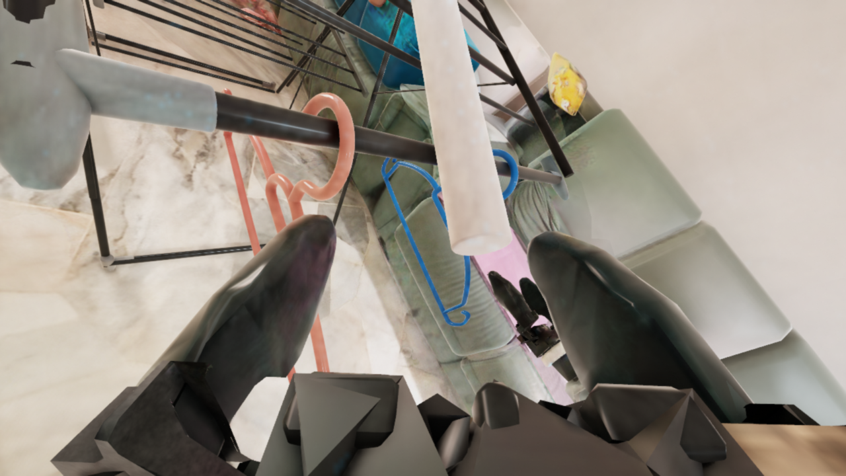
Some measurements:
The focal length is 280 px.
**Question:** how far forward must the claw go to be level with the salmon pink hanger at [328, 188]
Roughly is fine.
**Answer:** The salmon pink hanger at [328, 188]: 6 cm.

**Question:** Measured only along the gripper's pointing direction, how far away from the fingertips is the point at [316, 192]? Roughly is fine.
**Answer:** Roughly 6 cm.

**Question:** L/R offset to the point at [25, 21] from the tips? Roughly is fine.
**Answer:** 12 cm to the left, roughly.

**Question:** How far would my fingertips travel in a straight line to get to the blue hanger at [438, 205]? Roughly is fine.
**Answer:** roughly 27 cm

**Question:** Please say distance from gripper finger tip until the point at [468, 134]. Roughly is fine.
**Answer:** About 11 cm from the point at [468, 134].

